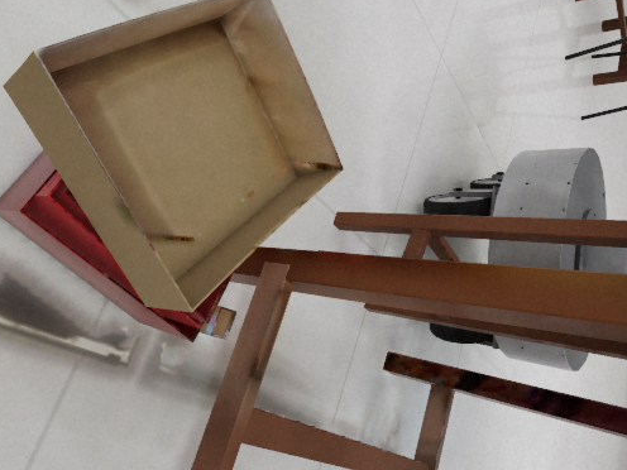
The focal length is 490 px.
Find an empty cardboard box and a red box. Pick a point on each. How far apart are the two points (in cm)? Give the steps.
Empty cardboard box: at (207, 157), depth ≈ 57.9 cm
Red box: at (101, 283), depth ≈ 55.9 cm
Gap in the image plane ≈ 19.0 cm
Depth gap = 57.9 - 55.9 = 2.0 cm
Straight-line distance = √(gap in the image plane² + depth gap²) = √(19.0² + 2.0²) = 19.1 cm
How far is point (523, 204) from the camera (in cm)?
105.7
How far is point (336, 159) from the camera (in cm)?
66.0
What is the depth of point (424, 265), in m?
0.524
